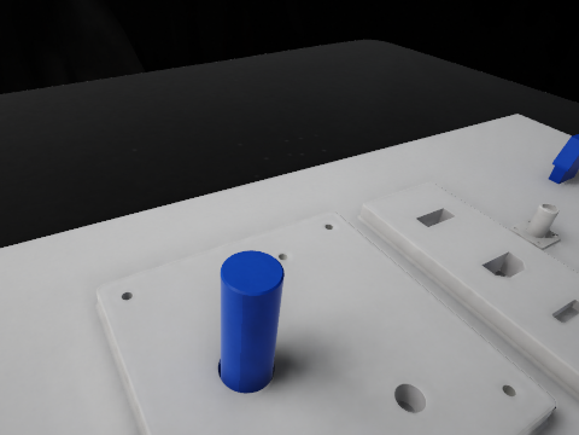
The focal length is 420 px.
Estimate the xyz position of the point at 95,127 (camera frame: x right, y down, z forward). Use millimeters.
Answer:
(-132, -61, 280)

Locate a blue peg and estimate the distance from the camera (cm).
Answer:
(241,364), 11.6 cm

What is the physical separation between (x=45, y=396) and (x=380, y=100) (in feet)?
1.06

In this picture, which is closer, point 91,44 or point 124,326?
point 124,326

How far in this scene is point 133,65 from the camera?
1081mm

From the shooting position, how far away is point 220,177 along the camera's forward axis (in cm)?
24.4

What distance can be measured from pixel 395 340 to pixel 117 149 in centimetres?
20.2

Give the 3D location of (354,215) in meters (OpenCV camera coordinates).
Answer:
(0.032, -0.001, 0.215)

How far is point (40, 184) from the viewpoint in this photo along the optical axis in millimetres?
222

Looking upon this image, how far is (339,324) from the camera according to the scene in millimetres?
147

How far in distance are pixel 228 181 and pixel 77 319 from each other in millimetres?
117

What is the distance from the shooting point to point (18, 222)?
0.639ft

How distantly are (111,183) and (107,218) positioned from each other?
3.3 centimetres

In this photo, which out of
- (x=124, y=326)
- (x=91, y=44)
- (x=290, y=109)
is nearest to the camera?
(x=124, y=326)

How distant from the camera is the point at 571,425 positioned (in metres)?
0.14

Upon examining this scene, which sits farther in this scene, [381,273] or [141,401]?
[381,273]

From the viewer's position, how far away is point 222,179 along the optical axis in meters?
0.24

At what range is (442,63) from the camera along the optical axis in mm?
472
